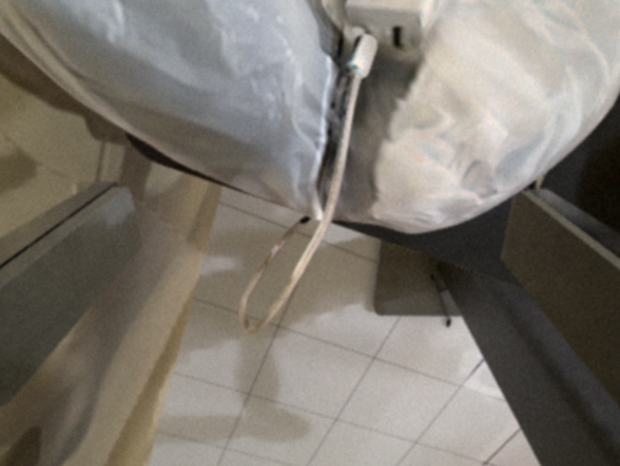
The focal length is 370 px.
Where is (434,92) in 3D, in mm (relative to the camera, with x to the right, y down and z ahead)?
(42, -47, 125)

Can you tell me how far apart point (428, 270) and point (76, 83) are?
1039 millimetres

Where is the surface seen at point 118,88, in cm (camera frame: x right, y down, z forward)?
(-4.7, -3.6, 9.4)

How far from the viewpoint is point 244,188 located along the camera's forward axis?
0.422 feet

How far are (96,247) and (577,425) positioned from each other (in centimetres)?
60.6

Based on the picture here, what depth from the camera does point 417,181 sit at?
12.8cm

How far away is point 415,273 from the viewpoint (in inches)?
41.42

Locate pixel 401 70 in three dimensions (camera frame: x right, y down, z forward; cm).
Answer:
(3.3, -5.9, 13.5)

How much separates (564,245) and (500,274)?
201 millimetres

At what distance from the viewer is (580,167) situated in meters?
0.208

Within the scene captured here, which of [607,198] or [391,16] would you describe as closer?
[391,16]

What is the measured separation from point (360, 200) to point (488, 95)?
0.059 m

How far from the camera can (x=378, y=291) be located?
1.083 meters

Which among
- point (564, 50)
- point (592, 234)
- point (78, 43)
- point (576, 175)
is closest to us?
point (592, 234)

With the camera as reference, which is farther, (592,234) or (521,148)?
(521,148)

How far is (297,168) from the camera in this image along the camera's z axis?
13.6cm

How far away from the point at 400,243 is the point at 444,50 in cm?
12.3

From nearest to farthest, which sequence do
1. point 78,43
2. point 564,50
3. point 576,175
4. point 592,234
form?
1. point 592,234
2. point 78,43
3. point 564,50
4. point 576,175

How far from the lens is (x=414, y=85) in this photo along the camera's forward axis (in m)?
0.130

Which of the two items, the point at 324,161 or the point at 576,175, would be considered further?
the point at 576,175

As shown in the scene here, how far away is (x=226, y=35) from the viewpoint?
8.8 cm

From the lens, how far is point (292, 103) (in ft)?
0.377

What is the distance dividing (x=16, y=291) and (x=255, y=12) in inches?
3.09
